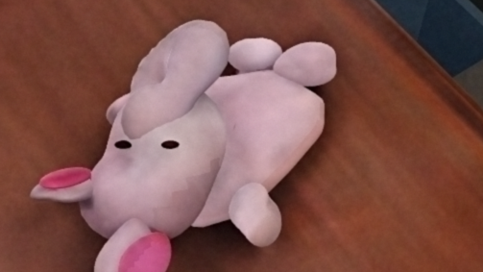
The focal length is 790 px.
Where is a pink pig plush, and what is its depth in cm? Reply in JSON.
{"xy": [223, 130], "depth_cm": 17.9}
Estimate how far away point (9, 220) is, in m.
0.195
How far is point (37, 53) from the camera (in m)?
0.221
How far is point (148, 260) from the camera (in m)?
0.167
